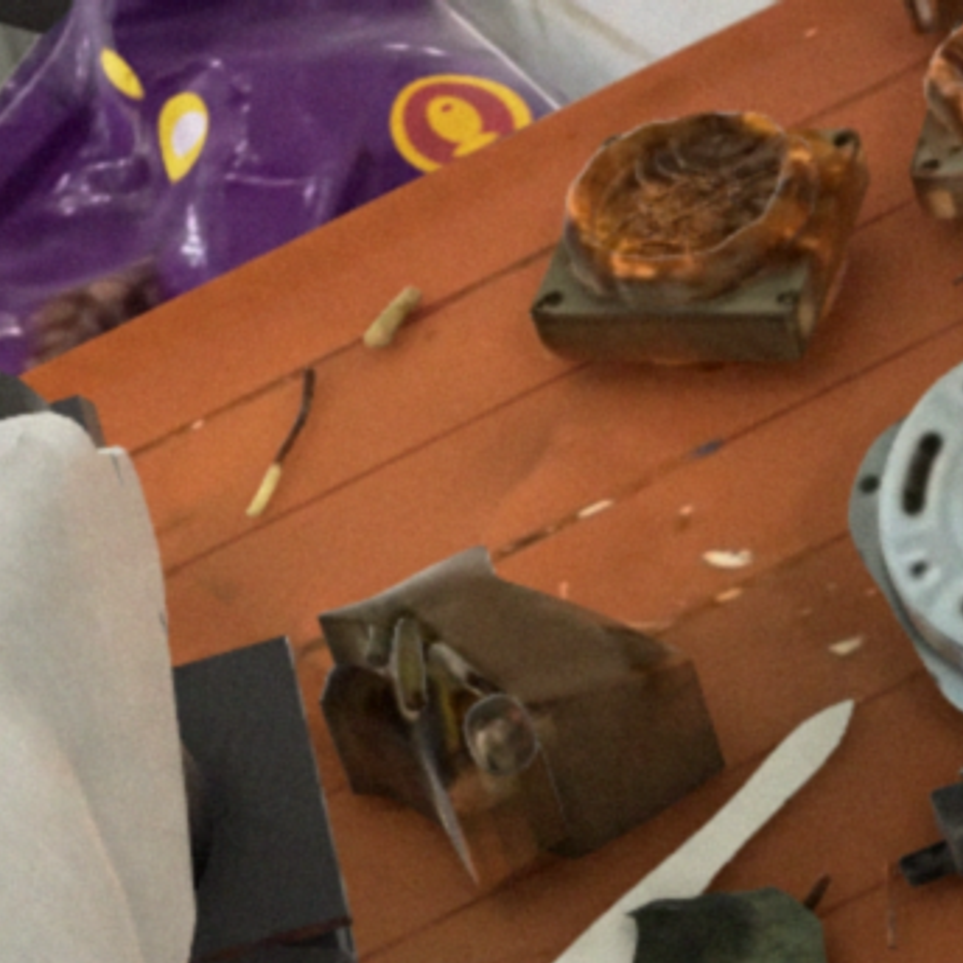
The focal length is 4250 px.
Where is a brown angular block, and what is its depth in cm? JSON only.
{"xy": [415, 712], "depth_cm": 103.2}
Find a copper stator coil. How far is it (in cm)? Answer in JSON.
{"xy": [678, 230], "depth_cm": 115.4}
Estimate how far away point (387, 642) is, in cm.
102.6
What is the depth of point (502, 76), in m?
1.885
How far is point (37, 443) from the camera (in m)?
0.658
